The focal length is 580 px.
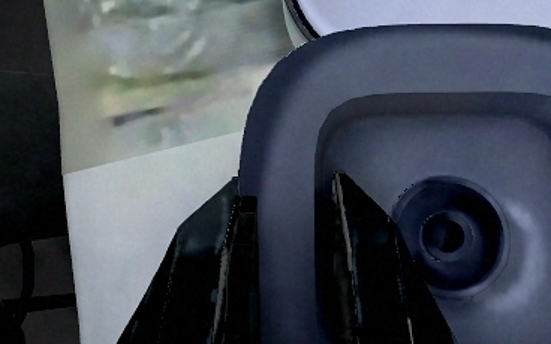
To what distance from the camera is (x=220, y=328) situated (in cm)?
7.2

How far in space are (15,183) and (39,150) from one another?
0.022m

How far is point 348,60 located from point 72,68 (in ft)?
0.476

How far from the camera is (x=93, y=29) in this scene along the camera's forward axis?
217mm

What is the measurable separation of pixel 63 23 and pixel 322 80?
0.496 ft

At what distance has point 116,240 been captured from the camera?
0.208 meters

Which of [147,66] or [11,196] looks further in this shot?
[11,196]

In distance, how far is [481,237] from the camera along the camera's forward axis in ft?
0.365

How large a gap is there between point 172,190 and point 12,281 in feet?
2.830

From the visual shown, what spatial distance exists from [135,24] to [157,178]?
5.9 cm

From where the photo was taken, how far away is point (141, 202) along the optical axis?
0.685ft

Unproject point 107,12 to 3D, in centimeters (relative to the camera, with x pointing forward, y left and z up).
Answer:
(21.7, 6.4, 6.1)

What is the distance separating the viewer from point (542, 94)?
0.100m

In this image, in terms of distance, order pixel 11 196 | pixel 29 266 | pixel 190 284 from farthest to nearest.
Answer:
pixel 29 266
pixel 11 196
pixel 190 284

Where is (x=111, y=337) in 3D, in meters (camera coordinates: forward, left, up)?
(0.204, 0.056, -0.056)

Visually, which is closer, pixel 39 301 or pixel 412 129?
pixel 412 129

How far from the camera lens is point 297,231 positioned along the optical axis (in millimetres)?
98

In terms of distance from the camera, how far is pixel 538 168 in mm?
109

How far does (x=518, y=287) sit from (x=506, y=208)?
0.048 feet

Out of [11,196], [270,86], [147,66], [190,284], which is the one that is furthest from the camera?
[11,196]

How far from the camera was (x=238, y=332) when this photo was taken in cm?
7.1

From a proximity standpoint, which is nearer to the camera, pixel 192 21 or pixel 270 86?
pixel 270 86

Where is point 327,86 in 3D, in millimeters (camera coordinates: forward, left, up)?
(102, -9, 15)
